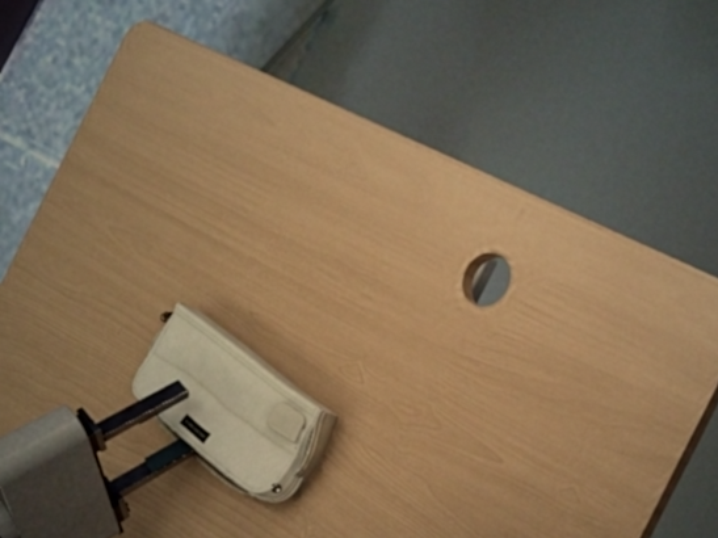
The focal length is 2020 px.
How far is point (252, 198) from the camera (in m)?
1.956
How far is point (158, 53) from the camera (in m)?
2.076
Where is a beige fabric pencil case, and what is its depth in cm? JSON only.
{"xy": [271, 440], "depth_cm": 182.6}
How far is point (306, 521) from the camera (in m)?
1.823
